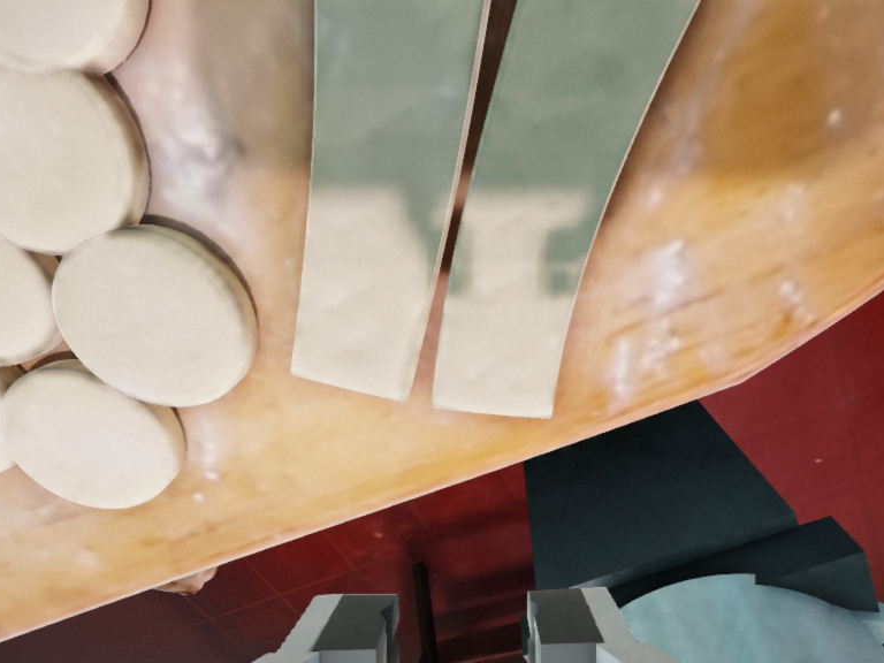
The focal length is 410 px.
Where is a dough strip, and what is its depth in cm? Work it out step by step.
Position in the image: (558, 165)
Edges: (472, 170), (603, 217)
Size in the image = √((603 - 472)² + (217 - 170)²) = 139 px
Real size ≈ 4.6 cm
Distance = focal length · real size / size in the image = 410 · 4.6 / 139 = 13.6 cm
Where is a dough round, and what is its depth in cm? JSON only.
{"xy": [60, 412], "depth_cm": 17.2}
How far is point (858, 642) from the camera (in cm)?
18.5
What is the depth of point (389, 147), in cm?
13.1
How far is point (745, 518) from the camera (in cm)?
21.3
